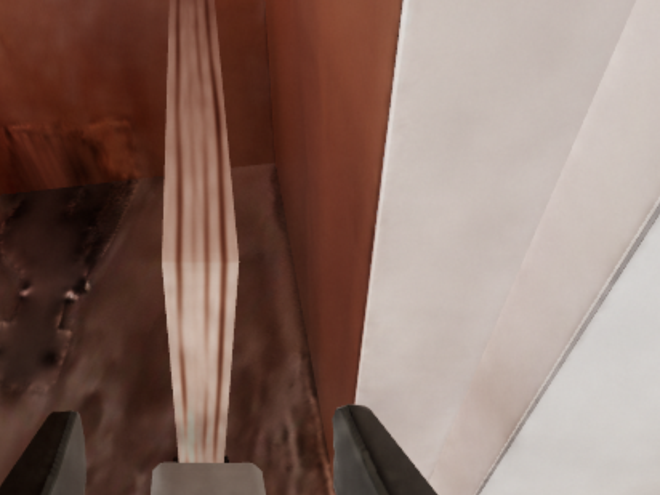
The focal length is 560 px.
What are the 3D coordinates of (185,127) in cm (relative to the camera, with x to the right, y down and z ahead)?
(-4.1, -3.3, 14.2)

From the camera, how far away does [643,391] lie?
0.18 meters

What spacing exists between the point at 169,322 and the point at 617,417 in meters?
0.13

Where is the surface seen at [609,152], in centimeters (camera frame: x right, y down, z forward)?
(4.7, -2.0, 12.3)

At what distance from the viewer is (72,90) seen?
399 mm

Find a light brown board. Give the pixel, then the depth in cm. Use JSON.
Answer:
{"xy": [204, 180], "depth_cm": 13.2}

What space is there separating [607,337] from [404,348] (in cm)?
5.7

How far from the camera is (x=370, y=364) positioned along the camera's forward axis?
0.661 feet

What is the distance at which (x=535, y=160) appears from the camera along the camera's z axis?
5.29 inches

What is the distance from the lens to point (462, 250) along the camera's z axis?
6.18 inches

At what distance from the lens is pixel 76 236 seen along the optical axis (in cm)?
45.1

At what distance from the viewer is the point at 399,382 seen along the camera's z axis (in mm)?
215

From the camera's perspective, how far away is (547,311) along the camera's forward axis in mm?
161
